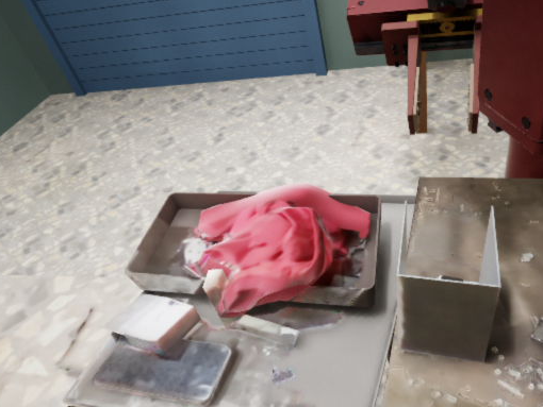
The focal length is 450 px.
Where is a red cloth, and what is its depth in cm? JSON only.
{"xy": [283, 241], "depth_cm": 50.4}
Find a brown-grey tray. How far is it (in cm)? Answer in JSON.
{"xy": [179, 214], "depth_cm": 74.2}
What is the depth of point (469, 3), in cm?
30.1
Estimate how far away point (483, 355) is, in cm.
32.5
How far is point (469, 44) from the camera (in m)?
0.328
